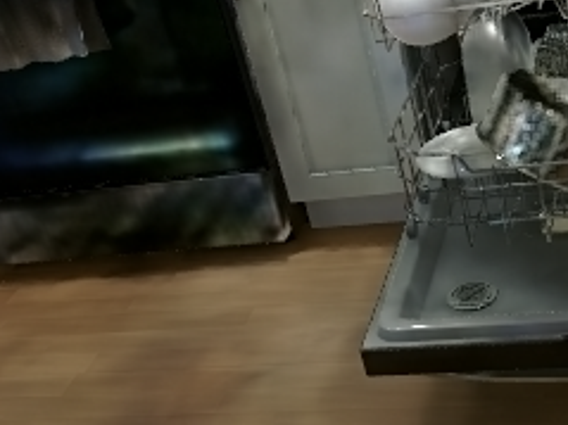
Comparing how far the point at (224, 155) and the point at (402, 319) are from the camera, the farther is the point at (224, 155).
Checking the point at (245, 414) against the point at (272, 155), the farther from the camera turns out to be the point at (272, 155).
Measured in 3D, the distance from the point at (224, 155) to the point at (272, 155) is 0.3 feet.
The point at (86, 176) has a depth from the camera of 7.4 feet.
